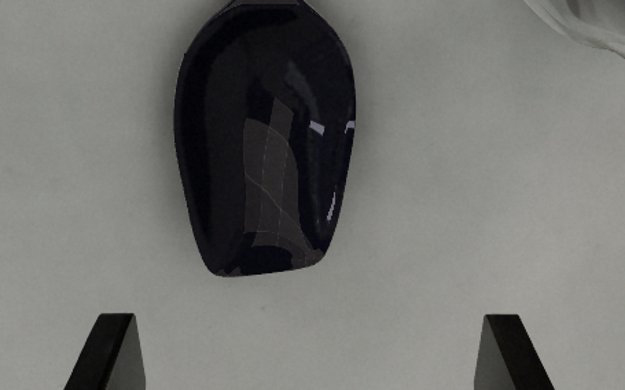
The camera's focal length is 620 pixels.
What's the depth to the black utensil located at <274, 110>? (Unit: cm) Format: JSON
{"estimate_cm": 19.5}

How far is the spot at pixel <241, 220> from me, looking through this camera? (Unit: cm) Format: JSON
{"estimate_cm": 20.1}

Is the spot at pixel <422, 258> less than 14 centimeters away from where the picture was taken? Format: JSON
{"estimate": false}

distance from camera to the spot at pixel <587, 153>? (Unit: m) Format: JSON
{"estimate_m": 0.260}

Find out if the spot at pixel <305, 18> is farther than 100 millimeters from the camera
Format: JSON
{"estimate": true}

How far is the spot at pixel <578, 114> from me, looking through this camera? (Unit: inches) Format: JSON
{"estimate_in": 9.6}

